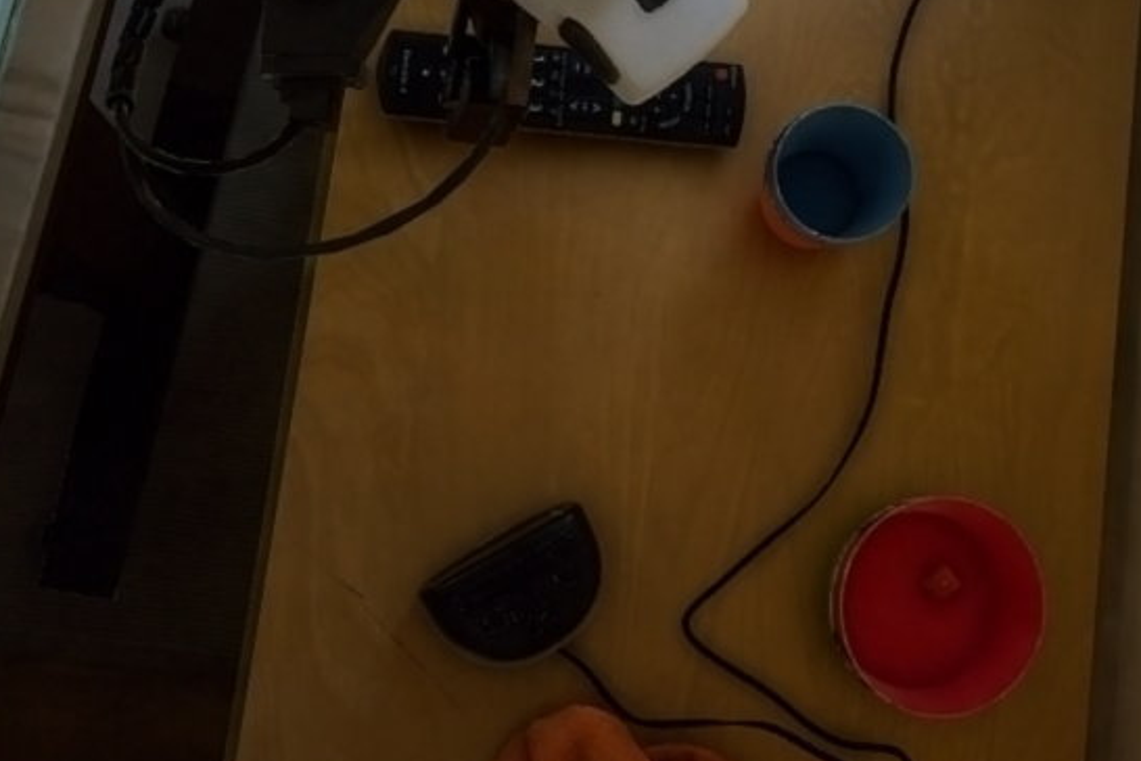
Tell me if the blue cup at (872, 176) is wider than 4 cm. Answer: yes
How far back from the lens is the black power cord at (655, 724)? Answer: The black power cord at (655, 724) sits about 85.1 cm away.
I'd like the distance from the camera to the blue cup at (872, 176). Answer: About 90.5 cm.
